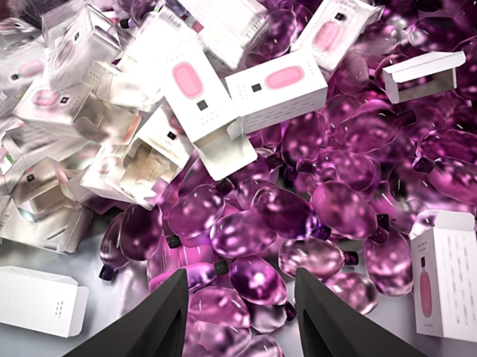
Input: Estimate the distance between the camera and the white box at (434, 263).
Output: 0.220 m
Input: How far should you strafe to line up with the dark purple bottle at (300, 217)?
Output: right: 0.054 m
Input: How far would the fingers have to move in a straight line to touch the pink bottle at (353, 220)?
Output: 0.165 m
Input: how much distance between gripper fingers and point (374, 274)
Output: 0.202 m
